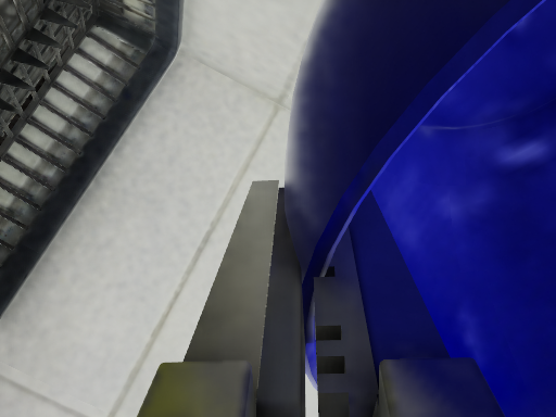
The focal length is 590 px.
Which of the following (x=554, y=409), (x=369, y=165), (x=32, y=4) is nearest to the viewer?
(x=369, y=165)

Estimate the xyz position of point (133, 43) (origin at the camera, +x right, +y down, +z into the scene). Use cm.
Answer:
(-15.2, -17.2, 62.1)

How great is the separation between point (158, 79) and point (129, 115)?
0.049m

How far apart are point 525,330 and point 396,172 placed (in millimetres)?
40

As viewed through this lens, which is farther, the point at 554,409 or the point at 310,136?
the point at 554,409

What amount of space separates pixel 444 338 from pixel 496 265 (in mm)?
22

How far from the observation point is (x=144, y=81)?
0.608 m

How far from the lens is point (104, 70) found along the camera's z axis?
23.87 inches

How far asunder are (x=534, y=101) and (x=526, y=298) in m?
0.040

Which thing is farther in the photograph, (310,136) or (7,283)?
(7,283)

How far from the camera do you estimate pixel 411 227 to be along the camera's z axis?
4.62 inches

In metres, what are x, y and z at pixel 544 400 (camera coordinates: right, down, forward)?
(0.049, 0.035, 0.109)

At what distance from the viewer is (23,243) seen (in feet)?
1.789

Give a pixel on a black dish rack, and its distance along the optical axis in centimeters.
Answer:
[144,39], 62.2 centimeters

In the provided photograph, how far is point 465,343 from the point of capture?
0.366 feet

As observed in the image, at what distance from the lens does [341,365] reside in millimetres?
43

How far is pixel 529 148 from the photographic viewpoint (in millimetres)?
125

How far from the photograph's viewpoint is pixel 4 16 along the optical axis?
48.3cm
